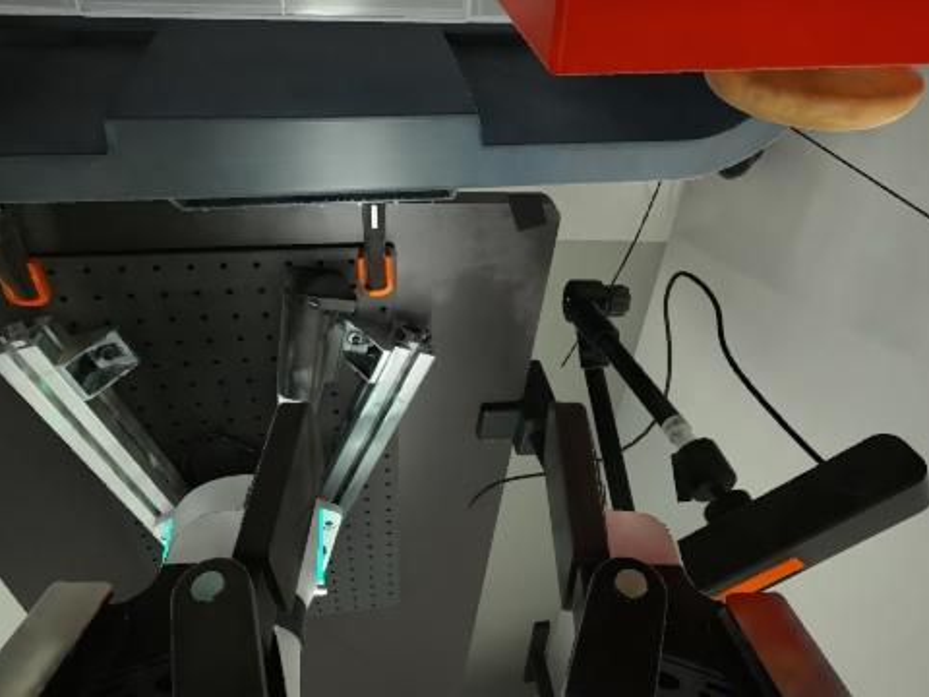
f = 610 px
Prompt: Compute the distance along the gripper's forward axis from the finger tips to pixel [506, 206].
Response: Approx. 0.365 m.

Prompt: lateral delta fingertips to pixel [506, 206]
Response: 0.043 m right.

